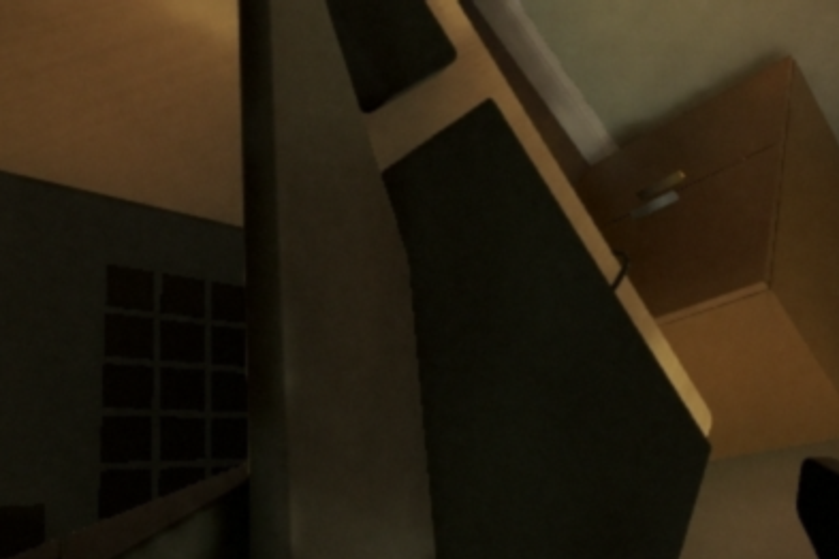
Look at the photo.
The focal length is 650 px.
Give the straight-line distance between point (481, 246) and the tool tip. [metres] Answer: ~0.326 m
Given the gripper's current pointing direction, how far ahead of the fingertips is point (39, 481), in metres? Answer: ~0.093 m
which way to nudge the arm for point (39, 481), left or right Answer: left
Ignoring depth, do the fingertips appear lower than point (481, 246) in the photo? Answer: yes
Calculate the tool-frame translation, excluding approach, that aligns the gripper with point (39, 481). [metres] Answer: 0.153 m left, then 0.045 m down
